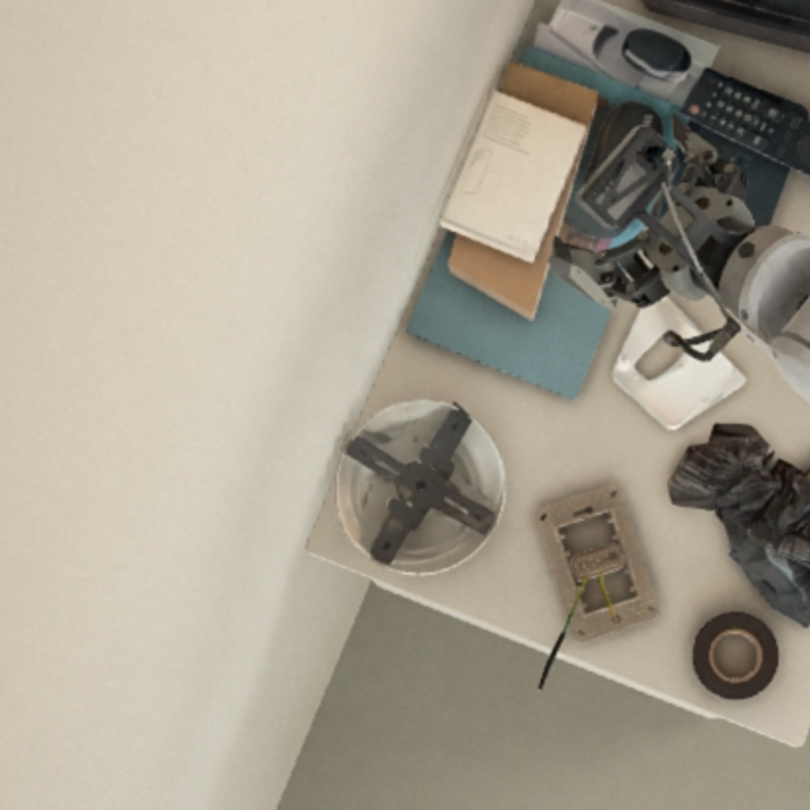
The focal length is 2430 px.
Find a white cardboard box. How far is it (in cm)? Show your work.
Position in the image: (480, 202)
Endpoints: (485, 243), (540, 107)
Span in the image = √((540 − 485)² + (243 − 107)²) = 147 px
Real span ≈ 12.5 cm
Distance = focal length × real span ÷ span in the image = 2430 × 12.5 ÷ 147 = 206.6 cm
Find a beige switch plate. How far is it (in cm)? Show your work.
Position in the image: (630, 549)
Endpoints: (550, 503), (595, 637)
Span in the image = √((595 − 550)² + (637 − 503)²) = 141 px
Real span ≈ 11.8 cm
Distance = focal length × real span ÷ span in the image = 2430 × 11.8 ÷ 141 = 203.4 cm
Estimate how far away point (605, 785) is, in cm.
275.2
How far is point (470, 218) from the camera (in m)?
2.025
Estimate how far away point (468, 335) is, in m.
2.070
